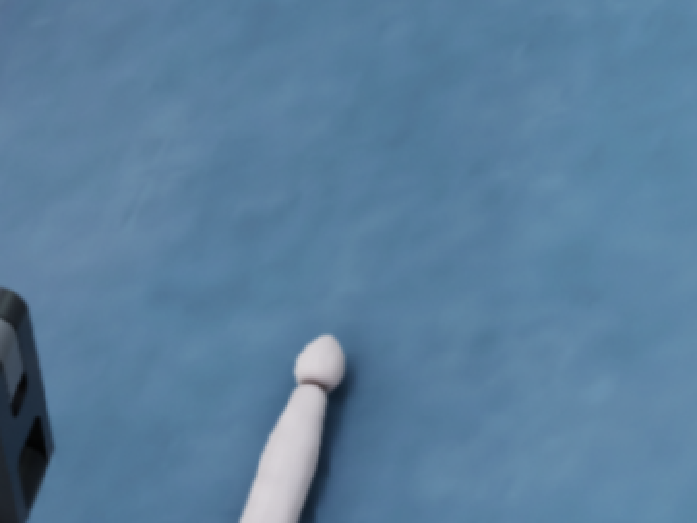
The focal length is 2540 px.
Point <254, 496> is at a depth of 686 millimeters.
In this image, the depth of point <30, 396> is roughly 544 millimeters.
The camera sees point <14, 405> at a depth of 539 millimeters.
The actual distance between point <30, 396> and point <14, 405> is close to 6 millimeters.
